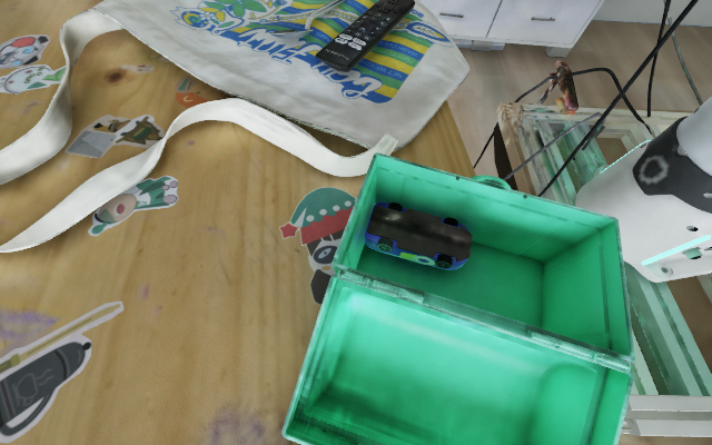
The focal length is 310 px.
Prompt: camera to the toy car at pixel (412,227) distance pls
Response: 20.1 centimeters

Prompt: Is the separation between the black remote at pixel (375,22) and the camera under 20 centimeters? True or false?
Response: false

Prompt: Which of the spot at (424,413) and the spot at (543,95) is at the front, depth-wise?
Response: the spot at (424,413)

